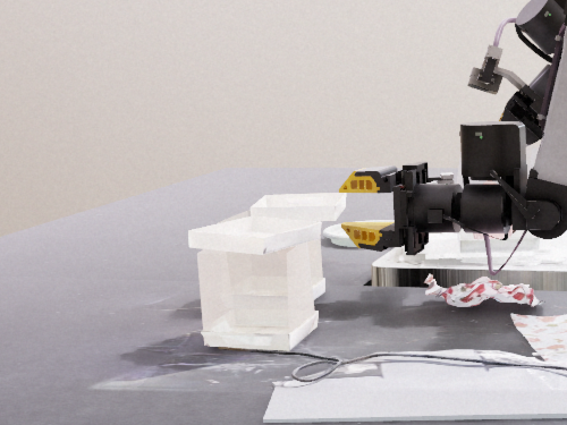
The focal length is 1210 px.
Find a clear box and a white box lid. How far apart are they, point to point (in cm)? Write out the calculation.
Clear box: at (280, 274), depth ≈ 121.0 cm
White box lid: at (222, 236), depth ≈ 122.0 cm
Offset in the image plane ≈ 7.1 cm
Depth offset = 122.0 - 121.0 = 1.0 cm
Straight-line distance = sqrt(offset in the image plane^2 + depth offset^2) = sqrt(7.1^2 + 1.0^2) = 7.2 cm
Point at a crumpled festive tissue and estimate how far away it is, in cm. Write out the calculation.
Location: (479, 288)
Edge pixels: (426, 289), (533, 294)
Apparent size = sqrt((533 - 426)^2 + (294 - 289)^2) = 107 px
Actual size ≈ 12.6 cm
Distance = focal length * actual size / apparent size = 1210 * 12.6 / 107 = 142.5 cm
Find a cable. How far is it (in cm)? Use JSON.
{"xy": [335, 363], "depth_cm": 116.4}
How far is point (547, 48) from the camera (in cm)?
157.1
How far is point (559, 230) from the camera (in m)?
1.329
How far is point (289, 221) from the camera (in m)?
1.297
